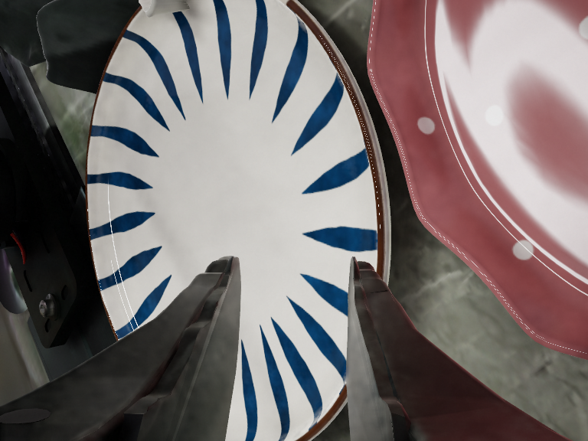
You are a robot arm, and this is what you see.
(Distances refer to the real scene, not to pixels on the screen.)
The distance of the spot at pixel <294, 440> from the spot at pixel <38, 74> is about 30.3 cm.
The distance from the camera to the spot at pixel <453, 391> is 8.6 cm.
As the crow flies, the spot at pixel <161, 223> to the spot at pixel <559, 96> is 20.8 cm.
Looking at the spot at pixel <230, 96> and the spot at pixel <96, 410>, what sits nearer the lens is the spot at pixel <96, 410>.
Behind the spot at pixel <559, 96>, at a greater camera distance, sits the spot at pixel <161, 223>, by 15.3 cm.
